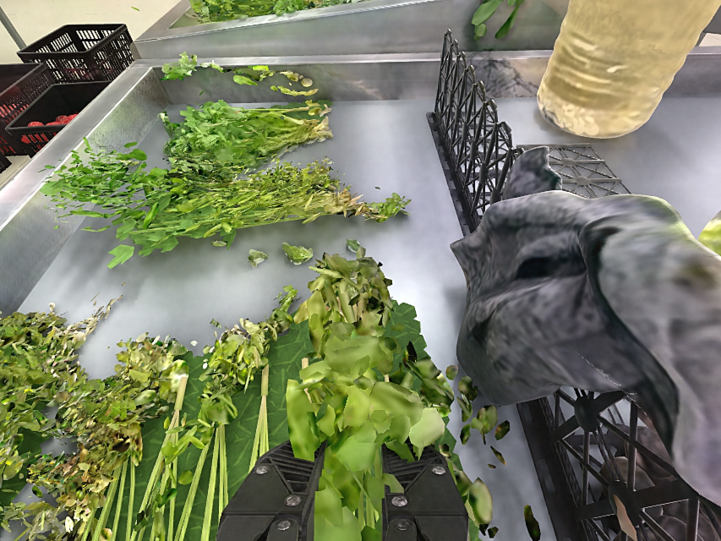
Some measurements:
**Question:** How far into the scene is the surface at column 194, row 539, counting from the camera? Report lengths in inches.
**Answer:** 8.5 inches

**Question:** Let me know the depth of the cilantro plant at column 366, row 342. Report lengths in inches.
**Answer:** 6.5 inches

**Question:** what is distance between the black plastic lattice divider at column 455, row 174 and the cilantro plant at column 366, row 342
Report lengths in inches.
**Answer:** 13.8 inches

